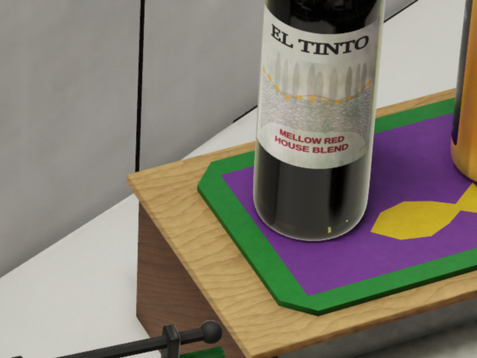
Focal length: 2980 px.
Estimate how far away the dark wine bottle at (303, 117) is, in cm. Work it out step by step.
Physical size ≈ 6.0 cm
Edge pixels: (257, 114), (374, 122)
Apparent size = sqrt((374 - 257)^2 + (122 - 114)^2) = 117 px
Depth = focal length * physical size / apparent size = 2980 * 6.0 / 117 = 152.8 cm
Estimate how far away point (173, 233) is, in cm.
156.5
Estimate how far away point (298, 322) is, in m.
1.517
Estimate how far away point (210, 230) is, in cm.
156.9
